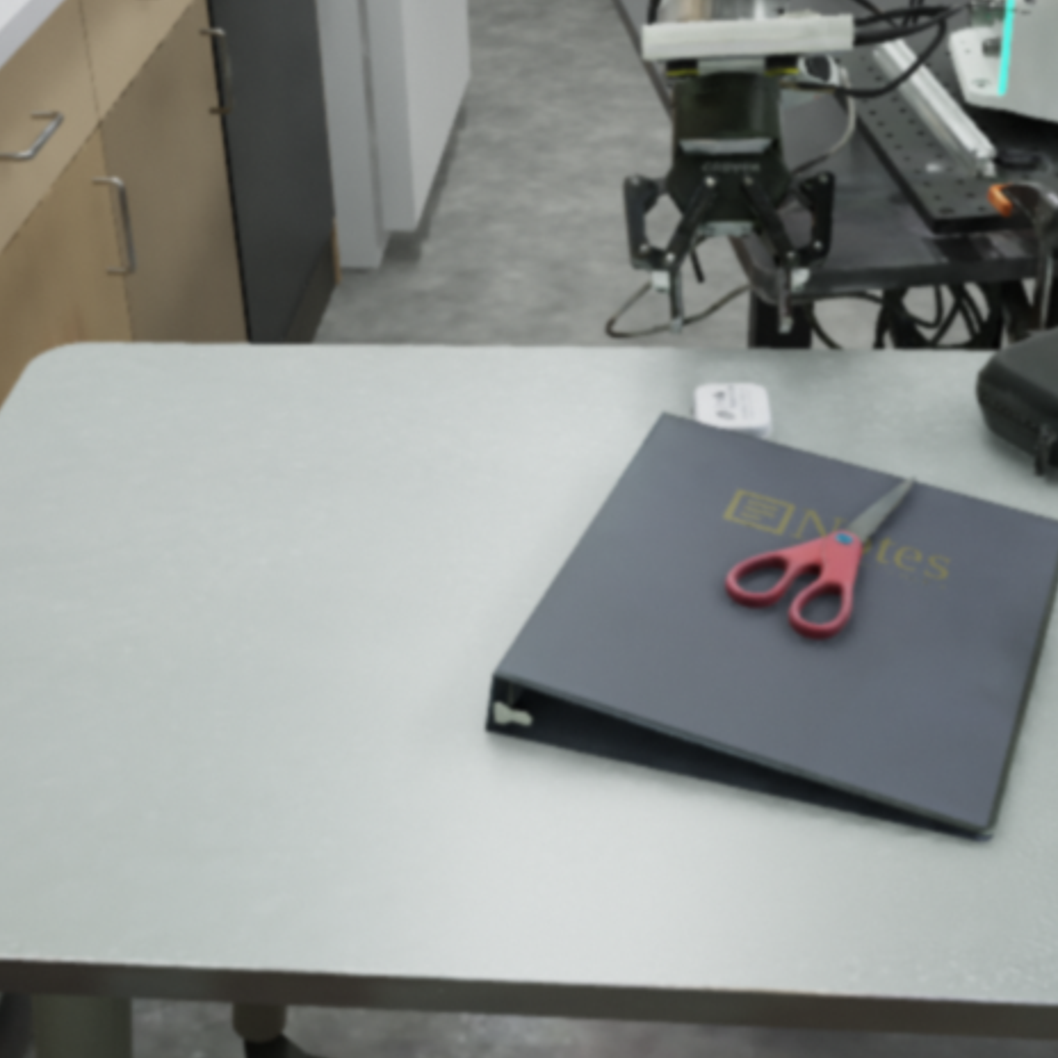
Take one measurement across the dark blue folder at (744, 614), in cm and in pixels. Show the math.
Real size ≈ 26.0 cm
Endpoints: (561, 568), (1032, 687)
Size in the image = √((1032 - 561)² + (687 - 568)²) = 486 px
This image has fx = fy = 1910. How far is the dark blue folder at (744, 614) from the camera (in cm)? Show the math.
Distance = focal length × real size / size in the image = 1910 × 26.0 / 486 = 102.2 cm
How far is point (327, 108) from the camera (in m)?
3.090
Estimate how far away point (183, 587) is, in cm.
112.9
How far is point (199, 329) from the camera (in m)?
2.340
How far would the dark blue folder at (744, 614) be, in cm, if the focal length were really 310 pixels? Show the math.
Distance = focal length × real size / size in the image = 310 × 26.0 / 486 = 16.6 cm
